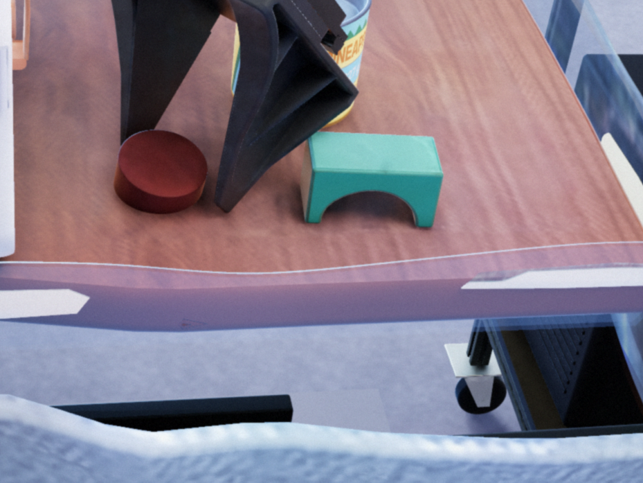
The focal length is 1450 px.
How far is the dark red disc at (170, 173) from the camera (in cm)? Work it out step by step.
Actual span ≈ 4.0 cm
Edge pixels: (116, 165), (205, 179)
Span in pixels = √((205 - 116)² + (179 - 165)²) = 90 px
Depth = focal length · actual span / span in pixels = 1450 · 4.0 / 90 = 64.4 cm
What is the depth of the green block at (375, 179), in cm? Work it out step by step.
Actual span ≈ 6.5 cm
Edge pixels: (300, 177), (442, 182)
Span in pixels = √((442 - 300)² + (182 - 177)²) = 142 px
Depth = focal length · actual span / span in pixels = 1450 · 6.5 / 142 = 66.4 cm
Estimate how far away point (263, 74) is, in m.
0.596
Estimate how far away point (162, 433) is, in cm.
39.8
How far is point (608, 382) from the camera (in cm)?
127.9
